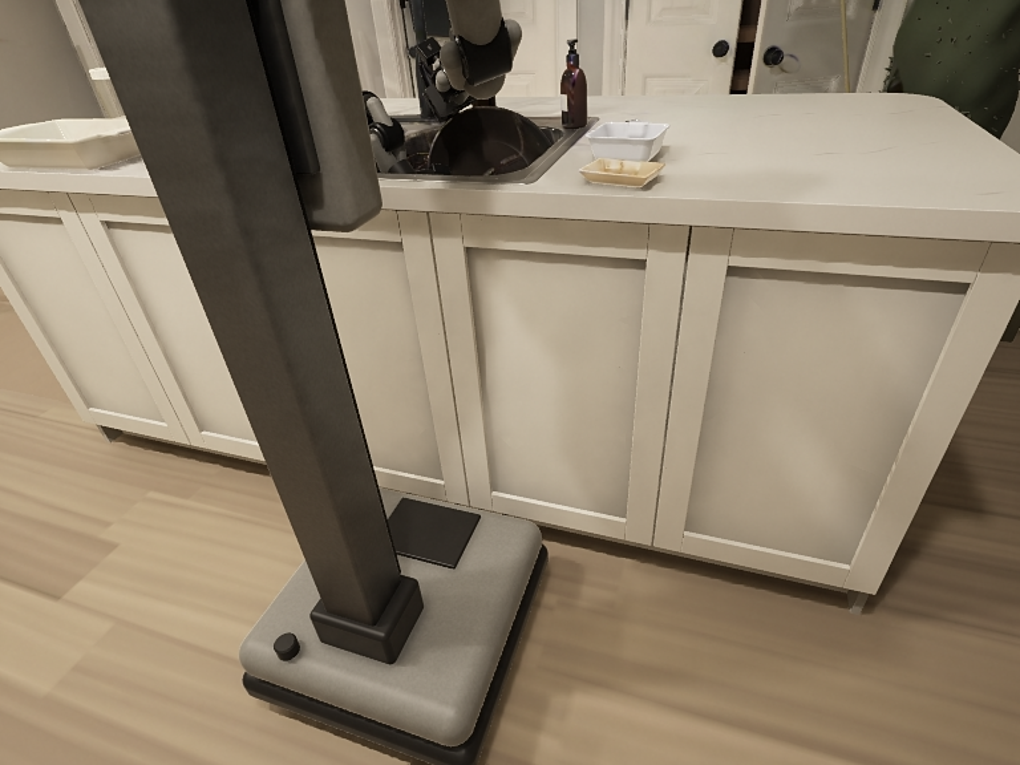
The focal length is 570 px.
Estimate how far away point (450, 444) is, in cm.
132.4
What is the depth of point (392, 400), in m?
1.324
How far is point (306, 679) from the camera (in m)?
1.015
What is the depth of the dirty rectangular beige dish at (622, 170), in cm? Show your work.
Actual size ≈ 11.9 cm
Edges: (579, 169), (655, 175)
Size in the image = sqrt((655 - 579)^2 + (175 - 169)^2) = 76 px
Depth = focal length * actual size / size in the image = 570 * 11.9 / 76 = 89.2 cm
